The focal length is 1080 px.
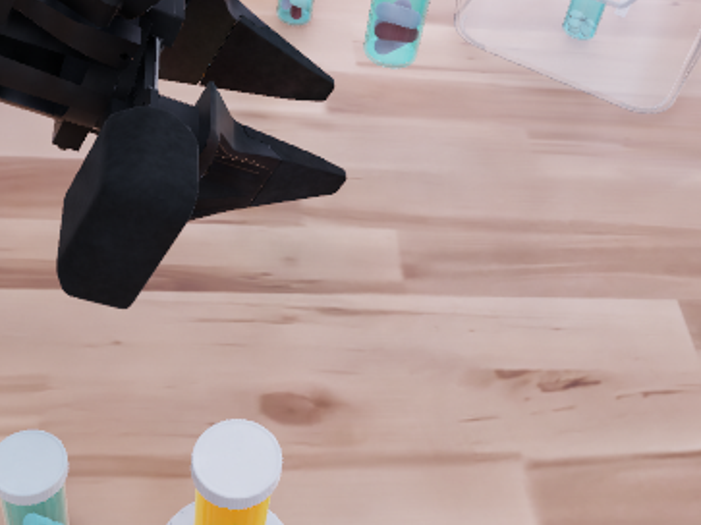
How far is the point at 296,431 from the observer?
0.477 metres

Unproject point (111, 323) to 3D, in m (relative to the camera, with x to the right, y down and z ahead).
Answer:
(-0.110, 0.028, 0.502)

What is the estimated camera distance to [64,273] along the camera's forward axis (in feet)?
1.137

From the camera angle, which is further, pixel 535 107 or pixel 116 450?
pixel 535 107

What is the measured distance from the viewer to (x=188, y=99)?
1.996ft

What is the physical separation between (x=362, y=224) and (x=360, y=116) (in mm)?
85

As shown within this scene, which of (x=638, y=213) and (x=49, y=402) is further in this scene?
(x=638, y=213)

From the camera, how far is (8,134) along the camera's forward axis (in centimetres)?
57.2

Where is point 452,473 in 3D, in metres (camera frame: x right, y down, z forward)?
(0.044, 0.091, 0.474)

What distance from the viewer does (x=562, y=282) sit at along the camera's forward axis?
555 millimetres

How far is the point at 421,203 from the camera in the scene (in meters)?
0.579

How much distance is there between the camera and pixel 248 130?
385mm

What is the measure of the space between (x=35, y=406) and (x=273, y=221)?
0.502ft

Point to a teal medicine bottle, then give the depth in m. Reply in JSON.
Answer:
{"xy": [387, 33], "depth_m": 0.415}

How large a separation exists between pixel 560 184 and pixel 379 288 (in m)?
0.136

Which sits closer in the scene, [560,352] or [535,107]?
[560,352]

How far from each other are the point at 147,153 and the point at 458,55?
14.87 inches

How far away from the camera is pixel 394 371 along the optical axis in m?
0.505
